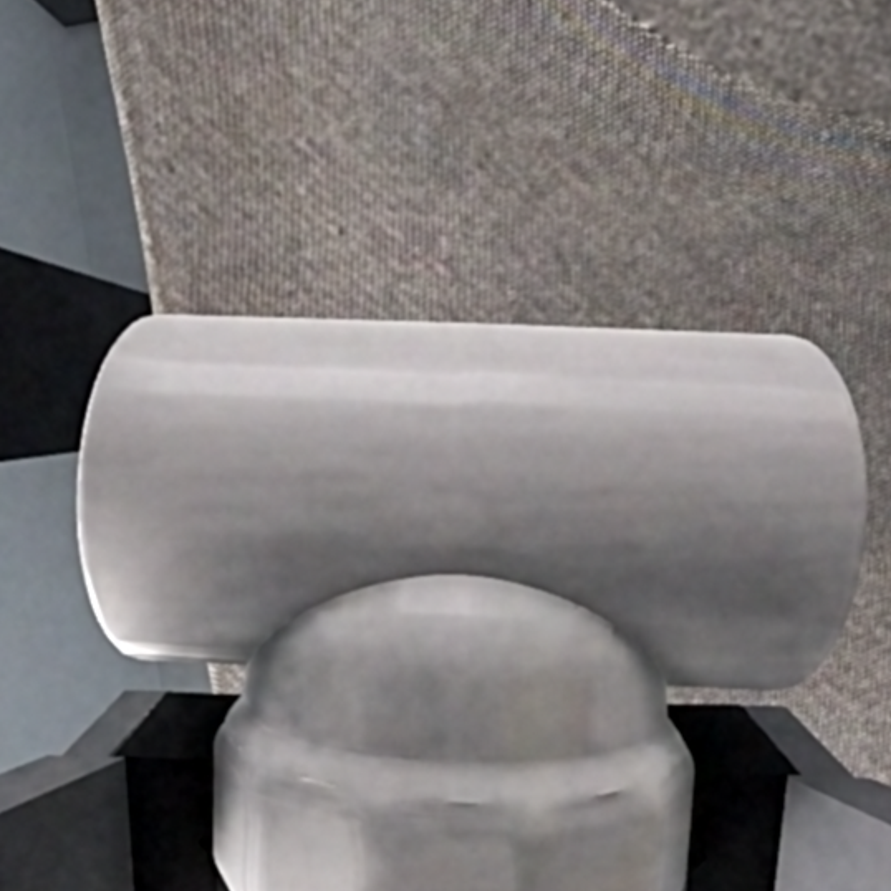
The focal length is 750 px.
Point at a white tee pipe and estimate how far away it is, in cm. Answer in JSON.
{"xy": [447, 585], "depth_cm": 6.0}
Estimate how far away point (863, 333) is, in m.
0.137
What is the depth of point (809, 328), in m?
0.138
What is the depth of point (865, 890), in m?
0.063
